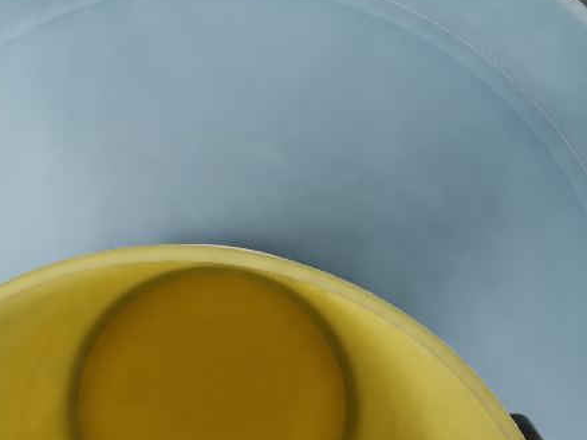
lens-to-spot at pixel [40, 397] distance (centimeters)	16.3
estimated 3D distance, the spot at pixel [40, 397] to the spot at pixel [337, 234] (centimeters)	6.1
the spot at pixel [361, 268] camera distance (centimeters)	18.9
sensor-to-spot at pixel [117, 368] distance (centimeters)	17.8
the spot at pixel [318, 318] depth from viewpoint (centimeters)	17.8
